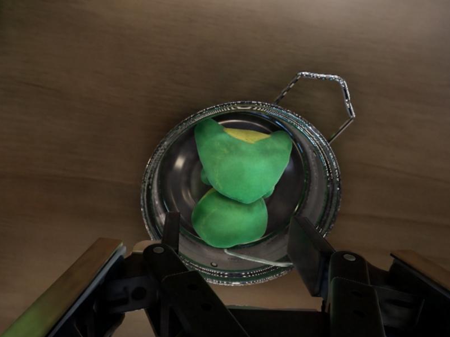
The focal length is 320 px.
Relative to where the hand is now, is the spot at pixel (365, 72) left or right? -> The spot at pixel (365, 72)? right.
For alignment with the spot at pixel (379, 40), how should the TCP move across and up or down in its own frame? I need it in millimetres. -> Go 72 mm right and 94 mm up.
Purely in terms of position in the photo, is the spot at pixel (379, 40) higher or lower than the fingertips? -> The spot at pixel (379, 40) is higher in the photo.
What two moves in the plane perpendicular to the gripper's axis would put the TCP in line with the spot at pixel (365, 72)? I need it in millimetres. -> It's 68 mm right and 79 mm up.
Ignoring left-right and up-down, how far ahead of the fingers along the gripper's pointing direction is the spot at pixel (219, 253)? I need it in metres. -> Approximately 0.019 m.
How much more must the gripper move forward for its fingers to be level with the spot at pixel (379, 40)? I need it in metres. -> Roughly 0.023 m.
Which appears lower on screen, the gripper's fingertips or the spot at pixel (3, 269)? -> In the photo, the spot at pixel (3, 269) appears lower than the gripper's fingertips.
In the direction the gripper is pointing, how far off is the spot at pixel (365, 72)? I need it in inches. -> Estimated 0.9 in.
